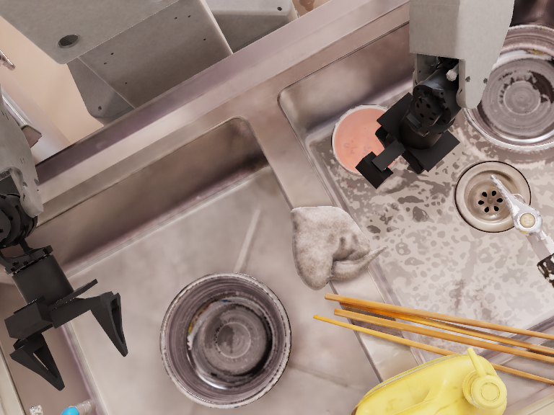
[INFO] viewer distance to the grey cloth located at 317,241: 93.4 centimeters
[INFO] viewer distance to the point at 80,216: 108.1 centimeters
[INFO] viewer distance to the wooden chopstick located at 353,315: 92.6 centimeters
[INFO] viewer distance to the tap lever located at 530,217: 72.4 centimeters
